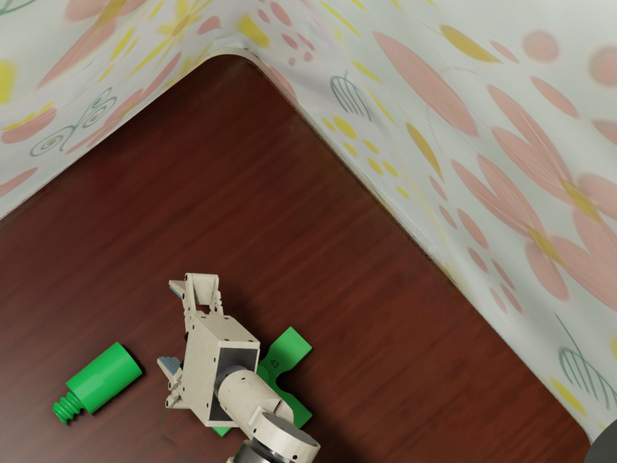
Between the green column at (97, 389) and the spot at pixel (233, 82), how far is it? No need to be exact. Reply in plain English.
About 0.4 m.
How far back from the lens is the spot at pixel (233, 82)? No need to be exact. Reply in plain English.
The camera is 1.7 m from the spot at pixel (233, 82).
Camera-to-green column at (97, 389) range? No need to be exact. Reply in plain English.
Close to 1.5 m.
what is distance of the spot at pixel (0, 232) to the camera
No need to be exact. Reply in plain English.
About 1.6 m from the camera.
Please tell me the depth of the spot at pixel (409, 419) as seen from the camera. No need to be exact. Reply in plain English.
Around 1.6 m.
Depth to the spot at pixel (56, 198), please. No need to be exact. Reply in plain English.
1.6 m or so.
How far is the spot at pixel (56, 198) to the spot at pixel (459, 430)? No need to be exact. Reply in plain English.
Roughly 0.5 m in a straight line.
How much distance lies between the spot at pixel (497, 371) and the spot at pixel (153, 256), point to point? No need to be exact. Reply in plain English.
About 0.4 m.
